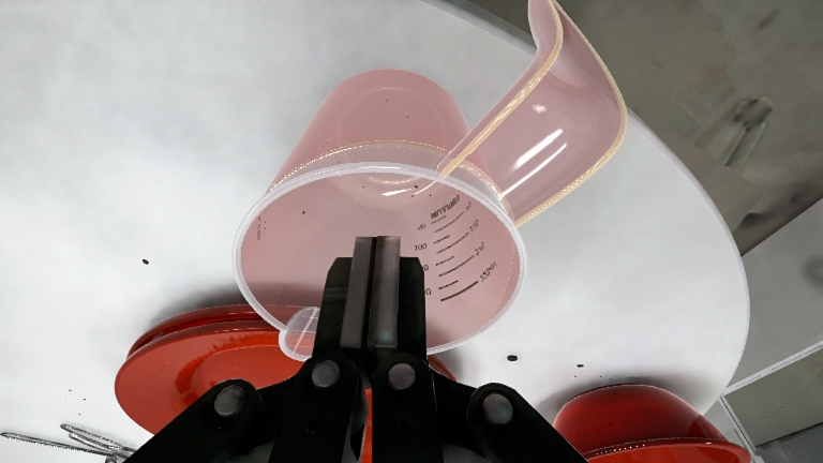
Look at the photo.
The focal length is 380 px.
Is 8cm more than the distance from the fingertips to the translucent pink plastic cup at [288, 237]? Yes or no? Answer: yes
